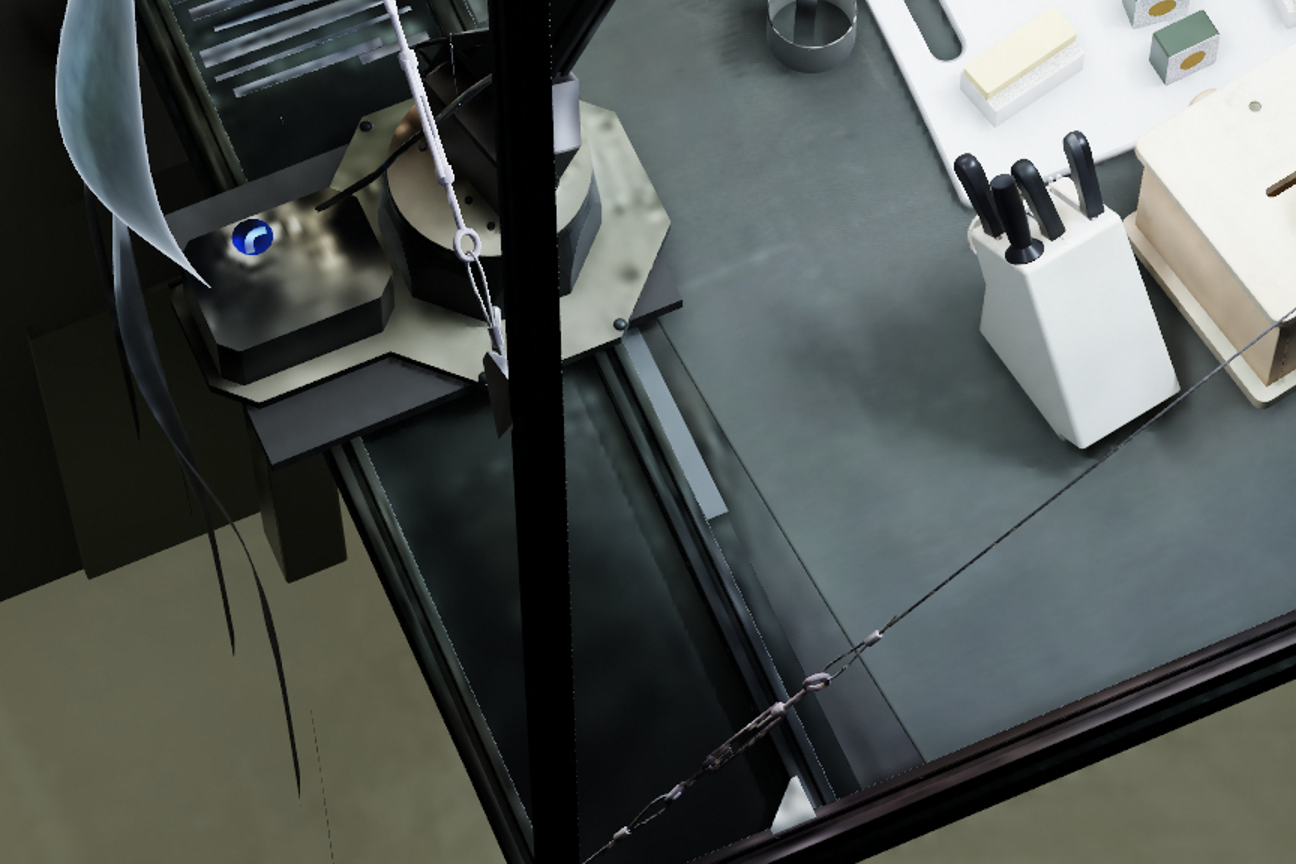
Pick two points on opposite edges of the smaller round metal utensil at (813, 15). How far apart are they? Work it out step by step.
True size ≈ 5.6 cm
Opposite edges: (766, 15), (856, 15)
Apparent size = 856 - 766 = 90 px
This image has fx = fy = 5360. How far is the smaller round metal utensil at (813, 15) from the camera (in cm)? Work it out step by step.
Depth = focal length * true size / apparent size = 5360 * 5.6 / 90 = 333.5 cm
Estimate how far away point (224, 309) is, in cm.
319.2
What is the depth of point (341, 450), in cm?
321.5
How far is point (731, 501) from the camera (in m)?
3.215
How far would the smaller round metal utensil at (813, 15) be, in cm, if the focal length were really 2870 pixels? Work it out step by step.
Depth = focal length * true size / apparent size = 2870 * 5.6 / 90 = 178.6 cm
